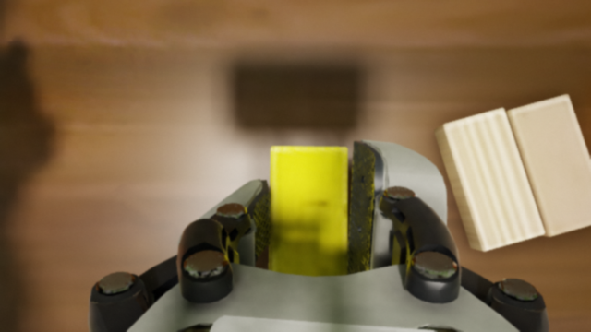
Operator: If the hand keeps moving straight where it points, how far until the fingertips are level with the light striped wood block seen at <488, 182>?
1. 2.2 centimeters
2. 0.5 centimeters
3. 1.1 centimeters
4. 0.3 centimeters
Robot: 1.
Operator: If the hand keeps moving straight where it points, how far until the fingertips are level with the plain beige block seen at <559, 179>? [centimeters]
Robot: 2.2 centimeters
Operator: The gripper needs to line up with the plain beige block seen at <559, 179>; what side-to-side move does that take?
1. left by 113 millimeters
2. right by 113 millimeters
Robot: 2.
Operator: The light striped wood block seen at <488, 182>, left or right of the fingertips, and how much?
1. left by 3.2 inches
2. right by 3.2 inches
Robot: 2.
